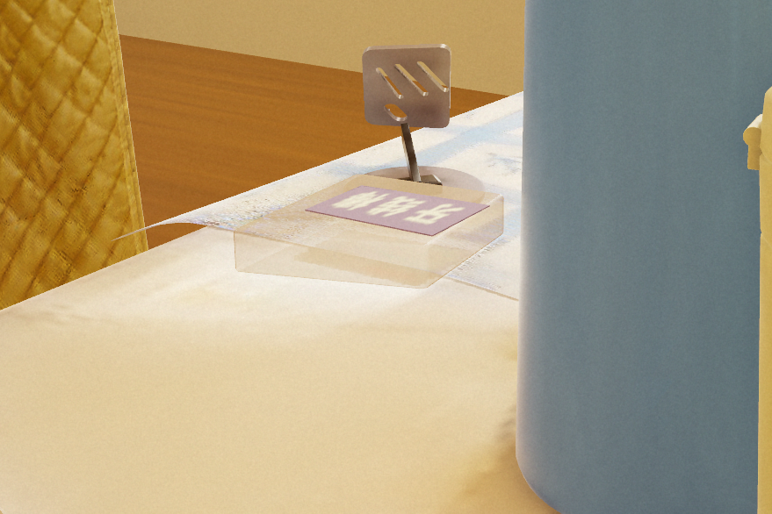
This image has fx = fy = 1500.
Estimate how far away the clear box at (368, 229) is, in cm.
82.3
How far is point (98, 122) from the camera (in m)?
1.309
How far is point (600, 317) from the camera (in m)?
0.519
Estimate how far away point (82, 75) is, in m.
1.290
